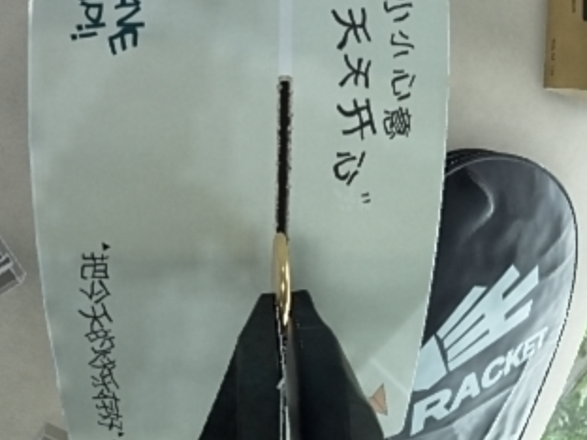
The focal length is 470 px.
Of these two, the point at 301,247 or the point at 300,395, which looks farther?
the point at 301,247

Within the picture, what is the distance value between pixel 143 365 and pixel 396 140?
0.097m

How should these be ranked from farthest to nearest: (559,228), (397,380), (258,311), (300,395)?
(559,228)
(397,380)
(258,311)
(300,395)

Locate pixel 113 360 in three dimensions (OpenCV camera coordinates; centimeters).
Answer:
(-4.9, 4.0, 11.9)

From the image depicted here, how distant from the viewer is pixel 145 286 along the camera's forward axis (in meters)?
0.117

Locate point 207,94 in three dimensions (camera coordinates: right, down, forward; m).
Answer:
(-0.021, -0.031, 0.111)

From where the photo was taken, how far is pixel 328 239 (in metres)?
0.134

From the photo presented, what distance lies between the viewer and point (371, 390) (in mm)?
157

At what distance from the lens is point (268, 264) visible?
0.129 m

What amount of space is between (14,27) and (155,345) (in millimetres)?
189

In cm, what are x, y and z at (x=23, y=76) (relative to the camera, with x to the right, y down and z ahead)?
(-14.1, -7.5, 20.8)

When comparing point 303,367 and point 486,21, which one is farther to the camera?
point 486,21

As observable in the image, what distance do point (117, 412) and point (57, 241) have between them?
0.182ft

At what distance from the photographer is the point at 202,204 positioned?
11.7cm

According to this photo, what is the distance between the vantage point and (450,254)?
0.298 meters

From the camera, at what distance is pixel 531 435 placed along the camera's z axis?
0.487 meters

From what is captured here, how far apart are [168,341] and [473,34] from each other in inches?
11.80

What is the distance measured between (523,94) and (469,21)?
81 mm

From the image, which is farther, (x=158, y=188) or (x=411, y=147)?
(x=411, y=147)

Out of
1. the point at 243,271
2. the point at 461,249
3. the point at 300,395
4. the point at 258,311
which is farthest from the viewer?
the point at 461,249

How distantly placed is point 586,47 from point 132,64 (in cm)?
34.6

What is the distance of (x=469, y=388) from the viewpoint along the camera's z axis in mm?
344

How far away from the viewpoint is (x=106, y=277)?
112mm
